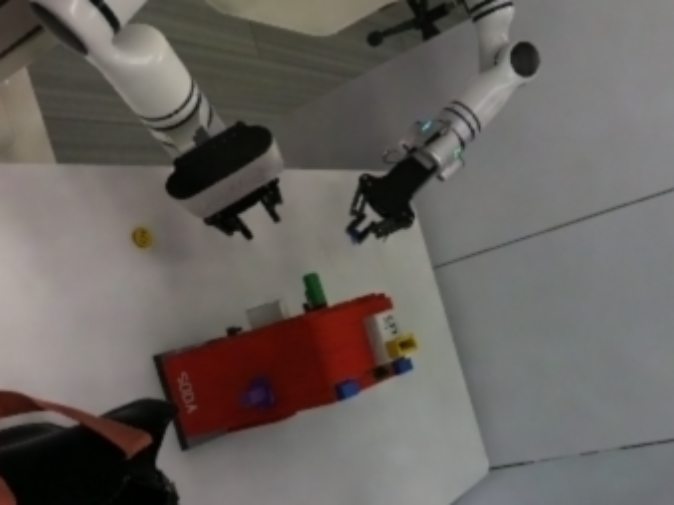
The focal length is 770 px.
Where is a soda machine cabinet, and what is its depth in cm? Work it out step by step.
Location: (206, 416)
Opposite edges: (272, 329), (297, 411)
Size in the image = sqrt((297 - 272)^2 + (411 - 329)^2) = 86 px
Physical size ≈ 8.6 cm
Depth = focal length * physical size / size in the image = 770 * 8.6 / 86 = 77.0 cm
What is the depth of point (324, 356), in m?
0.744
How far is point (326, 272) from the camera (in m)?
1.167
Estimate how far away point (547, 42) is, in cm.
130.4
